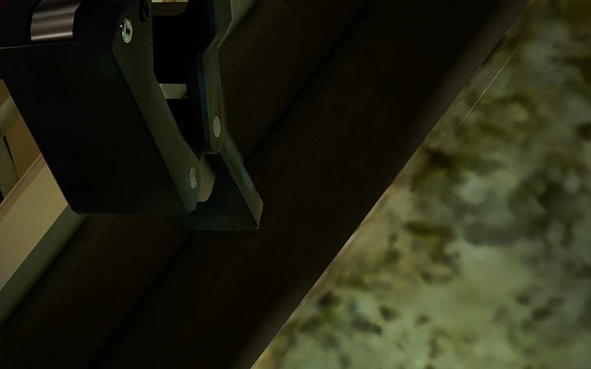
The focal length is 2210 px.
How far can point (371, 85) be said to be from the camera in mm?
762

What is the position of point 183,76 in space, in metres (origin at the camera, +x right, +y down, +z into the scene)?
(-0.025, -0.024, 0.490)

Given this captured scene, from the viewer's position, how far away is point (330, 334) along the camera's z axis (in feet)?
1.82

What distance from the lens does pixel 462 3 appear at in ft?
2.53

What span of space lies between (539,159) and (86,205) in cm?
14.7

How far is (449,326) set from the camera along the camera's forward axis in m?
0.56

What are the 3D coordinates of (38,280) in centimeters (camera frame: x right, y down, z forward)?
(-7.5, 2.8, 64.3)

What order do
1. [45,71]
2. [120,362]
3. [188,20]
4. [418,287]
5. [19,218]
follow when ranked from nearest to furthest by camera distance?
[45,71] → [188,20] → [418,287] → [19,218] → [120,362]

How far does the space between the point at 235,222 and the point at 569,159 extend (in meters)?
0.10

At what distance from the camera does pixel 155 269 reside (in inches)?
28.67

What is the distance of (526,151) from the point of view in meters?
0.57

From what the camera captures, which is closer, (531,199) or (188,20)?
(188,20)

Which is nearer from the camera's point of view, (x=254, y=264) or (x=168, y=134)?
(x=168, y=134)

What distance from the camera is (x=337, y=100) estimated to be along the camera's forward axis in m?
0.76

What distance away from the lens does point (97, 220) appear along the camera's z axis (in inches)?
25.58

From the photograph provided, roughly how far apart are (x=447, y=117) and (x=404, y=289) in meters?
0.05

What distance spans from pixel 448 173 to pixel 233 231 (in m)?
0.18

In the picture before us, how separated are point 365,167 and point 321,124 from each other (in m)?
0.02

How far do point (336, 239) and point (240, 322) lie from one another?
4.3cm

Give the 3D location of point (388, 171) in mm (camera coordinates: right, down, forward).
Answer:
(31, -4, 751)

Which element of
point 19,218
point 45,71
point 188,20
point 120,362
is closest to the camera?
point 45,71

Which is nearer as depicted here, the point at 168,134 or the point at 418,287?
the point at 168,134

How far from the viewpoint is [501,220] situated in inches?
22.33
